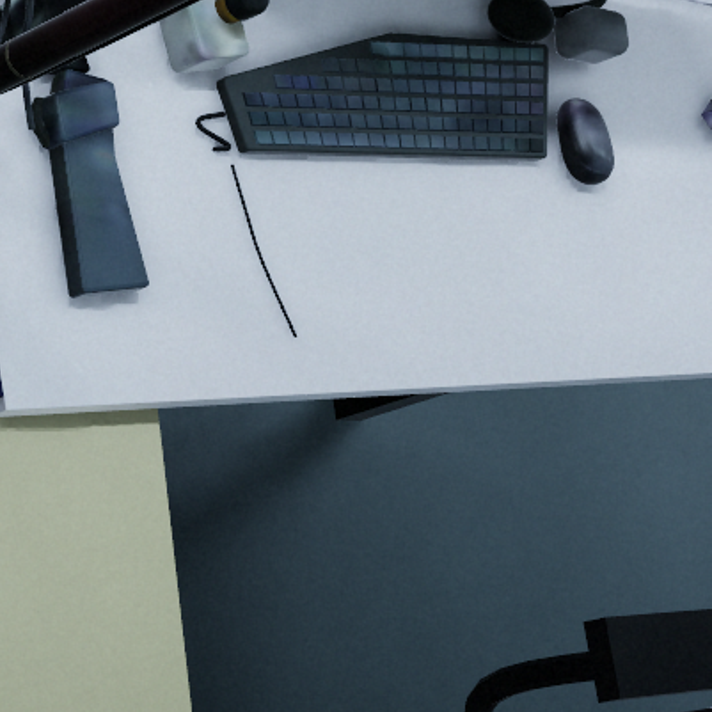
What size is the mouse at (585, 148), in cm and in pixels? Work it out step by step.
Actual size ≈ 8.2 cm
Edges: (573, 97), (595, 184)
Apparent size = √((595 − 573)² + (184 − 97)²) = 90 px
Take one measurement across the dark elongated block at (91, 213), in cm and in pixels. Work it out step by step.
Actual size ≈ 17.4 cm
Edges: (66, 69), (106, 294)
Apparent size = √((106 − 66)² + (294 − 69)²) = 229 px
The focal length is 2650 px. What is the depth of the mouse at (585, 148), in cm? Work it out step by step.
Depth = focal length × actual size / apparent size = 2650 × 8.2 / 90 = 241.4 cm
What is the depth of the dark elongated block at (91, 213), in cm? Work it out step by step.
Depth = focal length × actual size / apparent size = 2650 × 17.4 / 229 = 201.4 cm
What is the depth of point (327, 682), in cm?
300.8
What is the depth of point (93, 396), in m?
1.942
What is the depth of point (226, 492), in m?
2.993
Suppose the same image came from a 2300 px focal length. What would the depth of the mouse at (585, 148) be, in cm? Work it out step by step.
Depth = focal length × actual size / apparent size = 2300 × 8.2 / 90 = 209.6 cm
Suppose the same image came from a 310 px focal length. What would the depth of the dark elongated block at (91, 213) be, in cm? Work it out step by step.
Depth = focal length × actual size / apparent size = 310 × 17.4 / 229 = 23.6 cm
